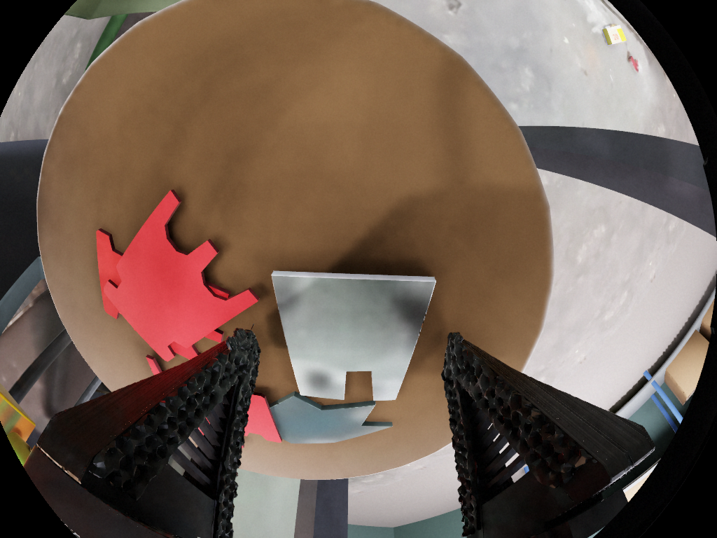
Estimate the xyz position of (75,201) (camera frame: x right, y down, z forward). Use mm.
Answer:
(-134, -32, 73)

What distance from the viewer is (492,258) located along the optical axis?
0.291 ft

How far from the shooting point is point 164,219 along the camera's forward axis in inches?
2.98

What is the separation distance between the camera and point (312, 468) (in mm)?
165

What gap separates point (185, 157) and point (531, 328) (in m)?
0.155

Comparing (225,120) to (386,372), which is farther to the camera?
(386,372)

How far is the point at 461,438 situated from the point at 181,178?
12.9cm

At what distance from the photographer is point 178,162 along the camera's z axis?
72 millimetres

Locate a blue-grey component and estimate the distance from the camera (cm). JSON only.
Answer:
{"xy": [292, 422], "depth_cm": 12.8}

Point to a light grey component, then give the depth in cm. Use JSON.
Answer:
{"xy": [345, 309], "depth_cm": 9.3}

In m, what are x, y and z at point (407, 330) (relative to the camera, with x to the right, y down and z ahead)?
(0.019, 0.023, 0.098)

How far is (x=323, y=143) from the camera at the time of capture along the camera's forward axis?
0.235 feet

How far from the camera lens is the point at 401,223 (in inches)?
3.27

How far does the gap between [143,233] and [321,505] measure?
0.294 meters

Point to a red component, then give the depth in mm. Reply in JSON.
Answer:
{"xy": [164, 314], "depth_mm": 94}

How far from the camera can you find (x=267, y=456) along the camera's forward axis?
0.519ft

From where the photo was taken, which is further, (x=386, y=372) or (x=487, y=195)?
(x=386, y=372)

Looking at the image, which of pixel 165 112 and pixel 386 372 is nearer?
pixel 165 112

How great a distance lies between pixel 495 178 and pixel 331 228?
56 millimetres

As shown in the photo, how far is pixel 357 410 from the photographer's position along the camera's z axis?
0.121 meters
